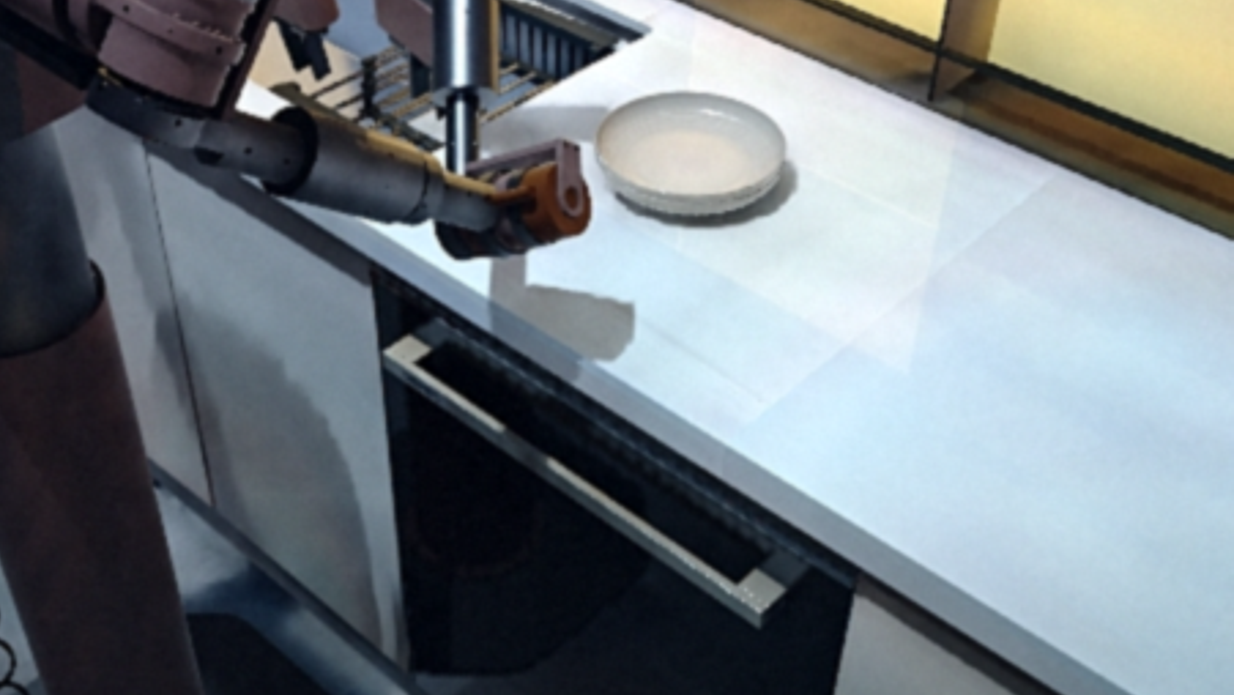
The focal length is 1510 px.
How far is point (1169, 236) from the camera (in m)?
1.46
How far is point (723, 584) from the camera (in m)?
1.29
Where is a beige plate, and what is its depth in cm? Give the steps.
Pixel: (641, 146)
Edge pixels: (597, 146), (784, 146)
Span in the image = 784 - 597 = 187 px
Real span ≈ 18.9 cm
Depth = focal length × real span / span in the image = 1510 × 18.9 / 187 = 152.6 cm
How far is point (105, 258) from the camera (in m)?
2.04
